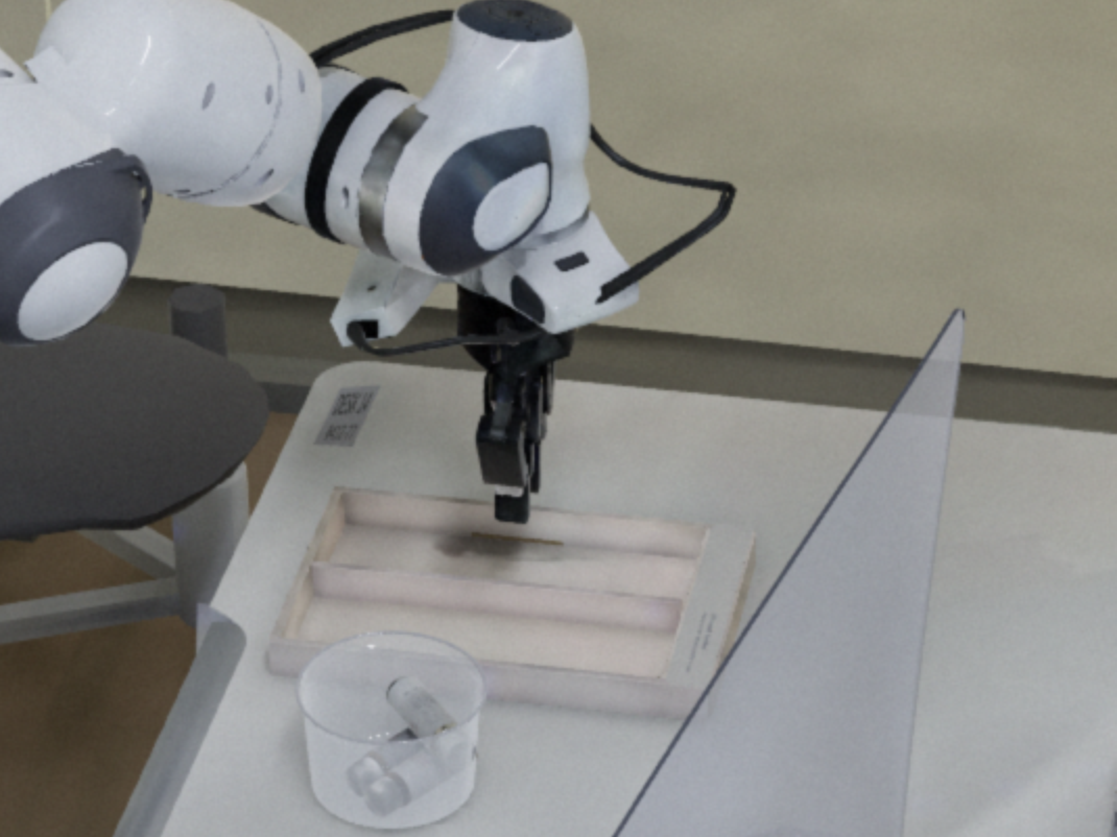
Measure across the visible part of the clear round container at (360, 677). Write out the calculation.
Physical span ≈ 10.4 cm
Opposite edges: (305, 729), (477, 729)
Apparent span = 477 - 305 = 172 px
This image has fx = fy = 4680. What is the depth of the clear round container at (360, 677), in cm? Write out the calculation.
Depth = focal length × physical span / apparent span = 4680 × 10.4 / 172 = 283.0 cm
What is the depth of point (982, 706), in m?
2.893
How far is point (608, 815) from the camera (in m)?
2.827
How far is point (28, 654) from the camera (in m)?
4.264
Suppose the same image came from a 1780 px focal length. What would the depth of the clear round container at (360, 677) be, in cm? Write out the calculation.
Depth = focal length × physical span / apparent span = 1780 × 10.4 / 172 = 107.6 cm
